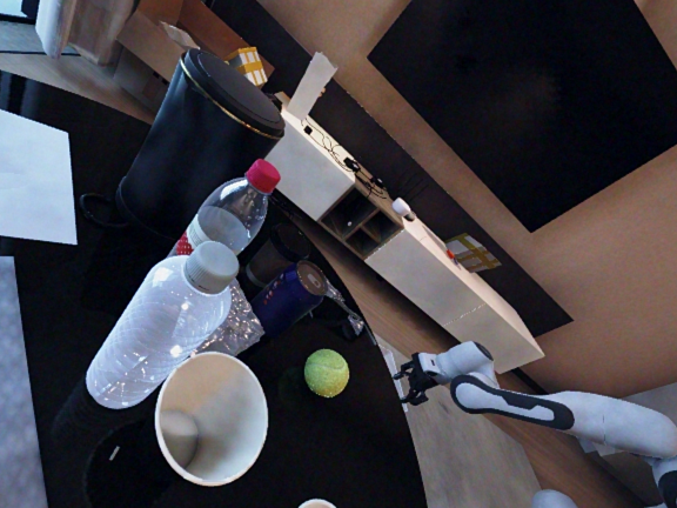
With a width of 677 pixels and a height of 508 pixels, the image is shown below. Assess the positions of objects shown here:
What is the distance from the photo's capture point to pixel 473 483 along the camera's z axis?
1316 mm

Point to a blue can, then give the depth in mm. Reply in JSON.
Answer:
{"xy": [299, 294], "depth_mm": 357}

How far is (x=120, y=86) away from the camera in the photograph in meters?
1.21

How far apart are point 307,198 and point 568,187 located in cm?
148.4

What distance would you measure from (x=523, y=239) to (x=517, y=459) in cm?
129.4

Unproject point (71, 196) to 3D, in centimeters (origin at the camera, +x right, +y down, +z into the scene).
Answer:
(-33.2, -7.0, 30.9)

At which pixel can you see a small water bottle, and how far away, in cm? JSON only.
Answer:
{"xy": [176, 328], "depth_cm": 16.3}

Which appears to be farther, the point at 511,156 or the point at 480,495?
the point at 511,156

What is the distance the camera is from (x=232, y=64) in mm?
1246

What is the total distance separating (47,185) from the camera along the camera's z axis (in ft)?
0.97

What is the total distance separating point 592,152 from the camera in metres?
1.76

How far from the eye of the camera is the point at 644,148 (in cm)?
174.8

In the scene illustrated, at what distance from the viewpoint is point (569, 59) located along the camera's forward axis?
60.40 inches

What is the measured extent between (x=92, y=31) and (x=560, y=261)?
2.86 m

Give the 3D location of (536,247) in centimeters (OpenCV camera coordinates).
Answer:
(126.2, -4.0, 215.3)

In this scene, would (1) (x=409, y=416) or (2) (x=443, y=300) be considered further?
(2) (x=443, y=300)

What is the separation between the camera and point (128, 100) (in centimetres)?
119.5

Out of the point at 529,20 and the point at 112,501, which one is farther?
the point at 529,20

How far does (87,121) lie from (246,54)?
43.94 inches

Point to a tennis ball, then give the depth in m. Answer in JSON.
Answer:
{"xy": [330, 366], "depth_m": 0.389}

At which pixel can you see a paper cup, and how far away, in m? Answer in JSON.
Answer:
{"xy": [219, 439], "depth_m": 0.247}
